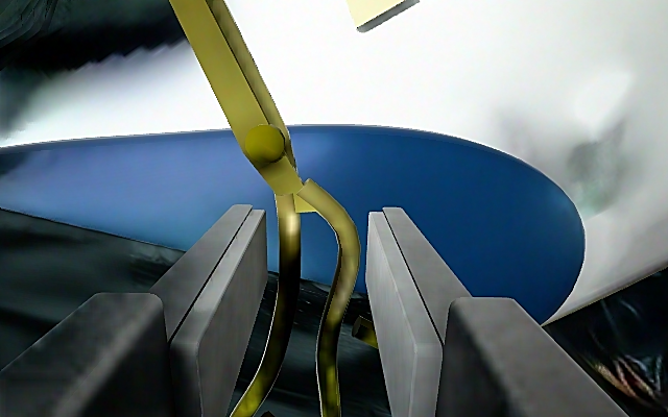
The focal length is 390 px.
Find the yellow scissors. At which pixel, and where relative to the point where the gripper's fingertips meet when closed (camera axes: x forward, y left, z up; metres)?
[232, 74], offset (-0.012, 0.016, 0.035)

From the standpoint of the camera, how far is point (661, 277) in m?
0.897

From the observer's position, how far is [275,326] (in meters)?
0.095

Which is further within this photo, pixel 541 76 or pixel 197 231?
pixel 541 76

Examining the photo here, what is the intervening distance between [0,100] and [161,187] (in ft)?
0.714

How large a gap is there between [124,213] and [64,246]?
33 mm

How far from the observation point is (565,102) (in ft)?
1.029

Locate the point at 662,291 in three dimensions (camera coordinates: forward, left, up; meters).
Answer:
(0.890, -0.747, -0.189)

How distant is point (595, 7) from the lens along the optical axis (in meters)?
0.292

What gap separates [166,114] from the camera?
1.024 feet

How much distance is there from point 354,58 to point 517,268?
19.1 cm

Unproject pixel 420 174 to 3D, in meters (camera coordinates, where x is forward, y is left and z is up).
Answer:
(0.201, -0.044, 0.017)

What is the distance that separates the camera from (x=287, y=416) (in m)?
0.236

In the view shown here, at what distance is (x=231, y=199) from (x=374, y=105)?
159 millimetres

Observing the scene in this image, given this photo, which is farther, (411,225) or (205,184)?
(205,184)

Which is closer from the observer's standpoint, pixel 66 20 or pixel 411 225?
pixel 411 225

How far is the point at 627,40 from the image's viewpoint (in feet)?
0.982

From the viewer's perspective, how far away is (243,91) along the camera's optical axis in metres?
0.079
